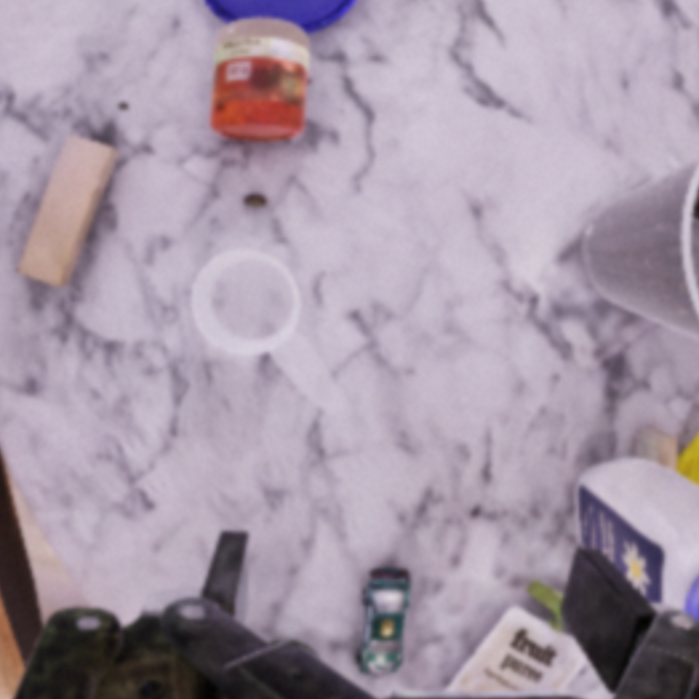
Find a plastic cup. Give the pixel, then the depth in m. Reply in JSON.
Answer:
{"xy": [628, 238], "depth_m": 0.266}

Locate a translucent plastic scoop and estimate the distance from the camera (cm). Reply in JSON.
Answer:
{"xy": [265, 308], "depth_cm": 31.7}

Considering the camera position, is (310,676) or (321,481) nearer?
(310,676)

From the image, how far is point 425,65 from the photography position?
0.314 m

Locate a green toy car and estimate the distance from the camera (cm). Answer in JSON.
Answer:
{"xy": [393, 585], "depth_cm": 32.7}

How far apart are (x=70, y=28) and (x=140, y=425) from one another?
22.5cm

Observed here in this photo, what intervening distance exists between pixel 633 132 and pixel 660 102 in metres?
0.030

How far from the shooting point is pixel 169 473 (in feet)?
1.053

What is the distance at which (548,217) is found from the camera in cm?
32.8

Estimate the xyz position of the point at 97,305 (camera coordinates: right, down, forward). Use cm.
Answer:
(-12.9, -2.7, 30.9)

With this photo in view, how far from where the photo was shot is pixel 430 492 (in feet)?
1.104

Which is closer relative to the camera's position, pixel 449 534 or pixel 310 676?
pixel 310 676

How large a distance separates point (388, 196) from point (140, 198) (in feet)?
0.410

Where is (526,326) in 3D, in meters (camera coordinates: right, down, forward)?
(0.095, -0.015, 0.332)

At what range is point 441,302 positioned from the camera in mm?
327

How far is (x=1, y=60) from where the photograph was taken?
28.9cm

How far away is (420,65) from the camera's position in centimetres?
31.3

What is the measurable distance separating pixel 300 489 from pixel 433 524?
0.255ft

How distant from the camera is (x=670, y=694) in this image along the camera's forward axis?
79mm
